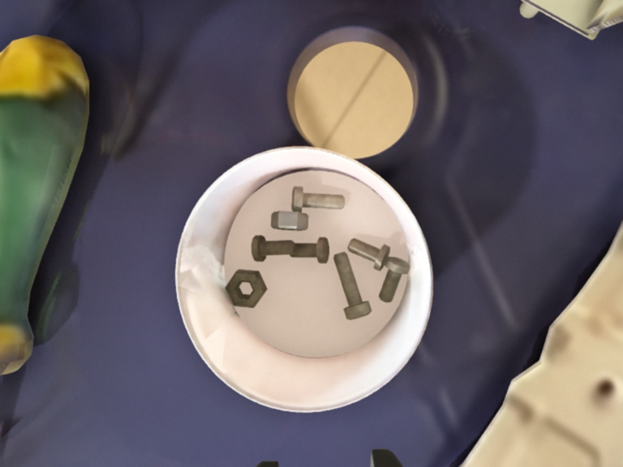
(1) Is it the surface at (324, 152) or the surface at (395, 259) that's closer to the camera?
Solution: That's the surface at (324, 152).
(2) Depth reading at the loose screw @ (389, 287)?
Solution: About 20.5 centimeters from the camera.
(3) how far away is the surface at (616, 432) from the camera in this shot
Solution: 19.4 centimeters.
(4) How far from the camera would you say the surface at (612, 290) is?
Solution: Depth: 19.3 centimeters.
